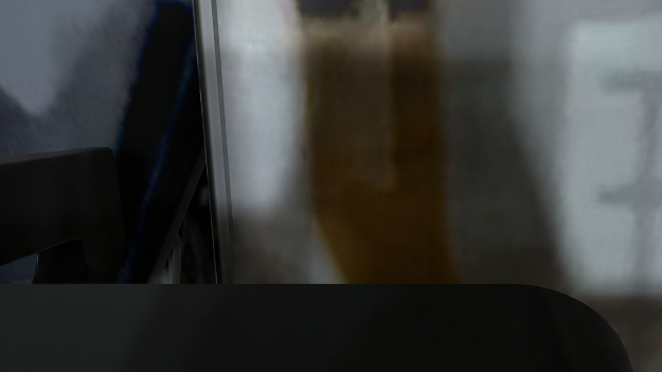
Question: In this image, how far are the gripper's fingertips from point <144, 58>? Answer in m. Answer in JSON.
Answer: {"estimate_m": 0.051}

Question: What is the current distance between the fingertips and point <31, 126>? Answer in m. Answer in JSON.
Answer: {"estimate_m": 0.072}

